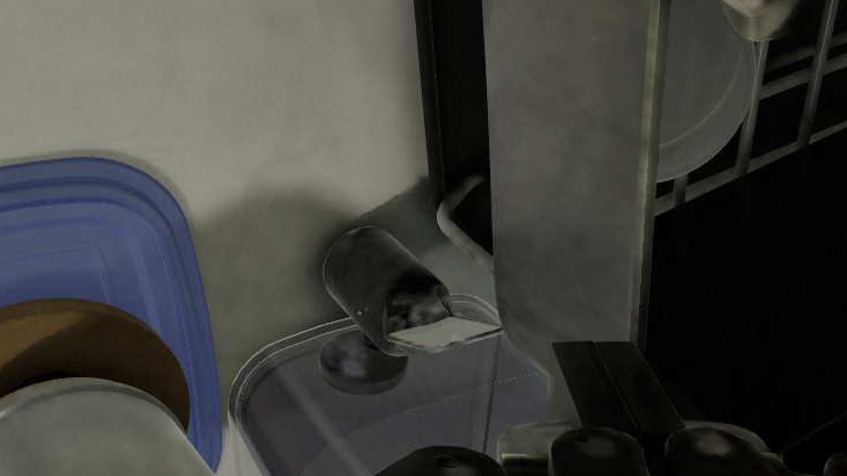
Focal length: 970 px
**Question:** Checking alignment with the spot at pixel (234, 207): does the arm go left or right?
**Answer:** Left

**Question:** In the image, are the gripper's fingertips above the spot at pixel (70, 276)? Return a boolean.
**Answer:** False

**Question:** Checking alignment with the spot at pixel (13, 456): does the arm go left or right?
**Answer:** Left

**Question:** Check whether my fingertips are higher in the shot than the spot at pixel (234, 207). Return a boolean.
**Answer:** False

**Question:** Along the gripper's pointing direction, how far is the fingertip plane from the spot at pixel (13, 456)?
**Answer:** Approximately 84 mm

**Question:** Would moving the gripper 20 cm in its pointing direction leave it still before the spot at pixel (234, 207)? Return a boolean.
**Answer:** False

